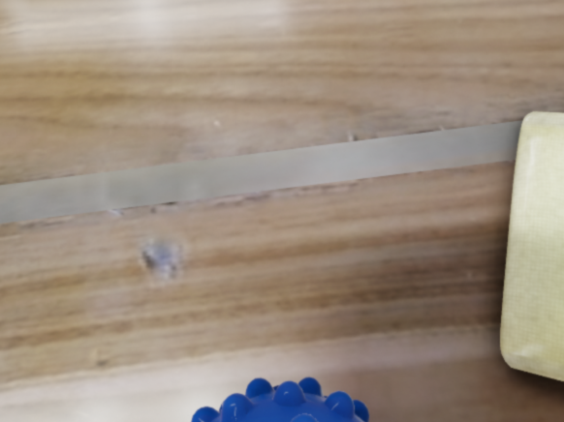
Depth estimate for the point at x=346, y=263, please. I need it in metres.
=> 0.163m
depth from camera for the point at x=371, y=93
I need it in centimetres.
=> 17.5cm
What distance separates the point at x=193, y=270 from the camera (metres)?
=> 0.171m
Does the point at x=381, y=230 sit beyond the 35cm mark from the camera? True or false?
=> false
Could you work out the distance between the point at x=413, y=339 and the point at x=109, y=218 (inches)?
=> 5.5in
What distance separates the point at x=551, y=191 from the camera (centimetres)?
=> 14.4cm
